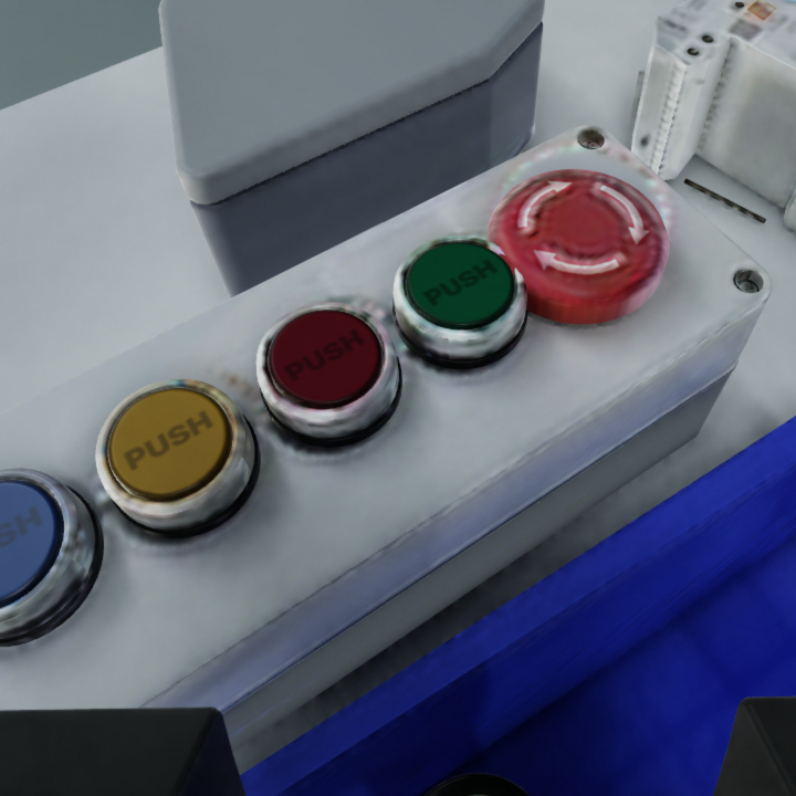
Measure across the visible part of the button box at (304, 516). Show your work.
Real size ~ 9.2 cm
Edges: (202, 311), (374, 656)
Size in pixels = sqrt((374 - 202)**2 + (656 - 311)**2) = 385 px
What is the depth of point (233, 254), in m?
0.242
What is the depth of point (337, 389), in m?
0.159
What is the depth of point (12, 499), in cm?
14.6
